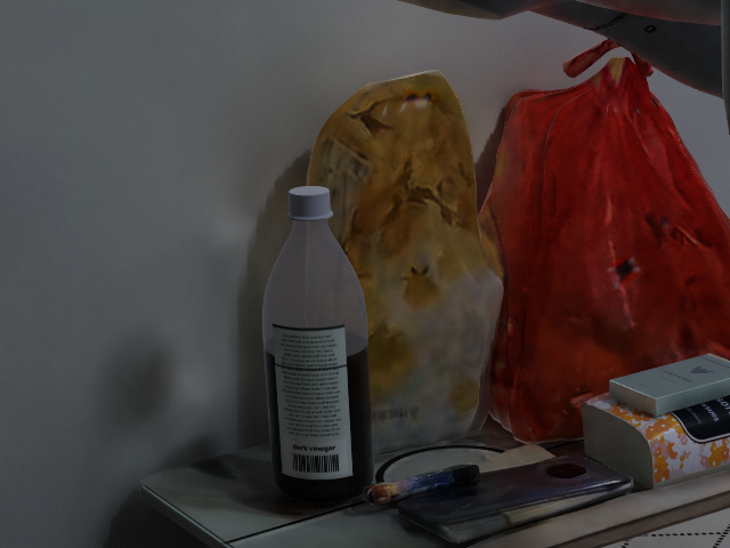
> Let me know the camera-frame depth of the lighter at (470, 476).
1.28 meters
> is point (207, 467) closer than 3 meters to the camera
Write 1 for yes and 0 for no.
1
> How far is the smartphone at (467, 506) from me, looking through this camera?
1.24 meters
